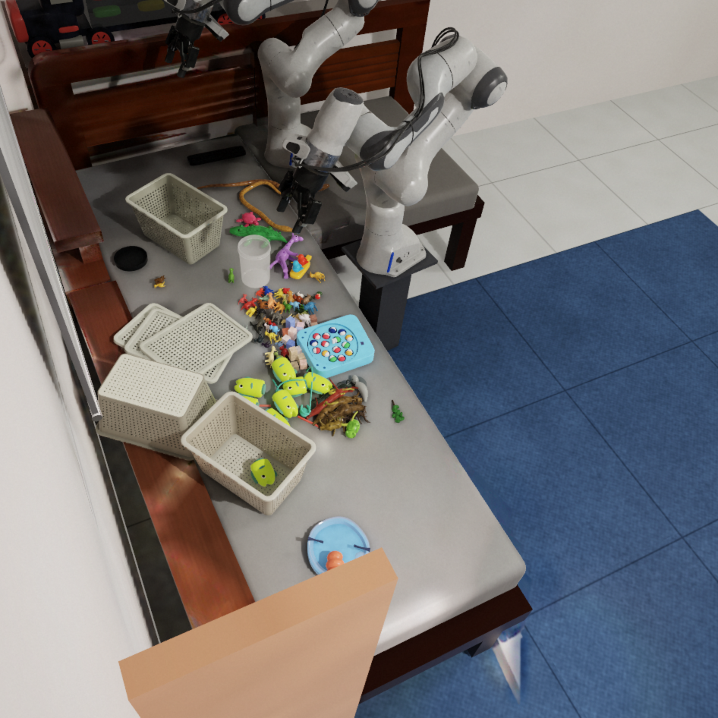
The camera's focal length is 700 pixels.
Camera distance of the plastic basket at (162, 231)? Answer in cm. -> 208 cm
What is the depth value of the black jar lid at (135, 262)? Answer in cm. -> 211 cm
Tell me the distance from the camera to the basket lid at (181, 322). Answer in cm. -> 192 cm
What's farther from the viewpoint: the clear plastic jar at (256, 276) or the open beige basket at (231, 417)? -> the clear plastic jar
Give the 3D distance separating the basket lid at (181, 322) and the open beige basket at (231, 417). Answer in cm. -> 37 cm
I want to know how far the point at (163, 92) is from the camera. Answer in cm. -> 235 cm
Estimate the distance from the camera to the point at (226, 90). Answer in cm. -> 245 cm
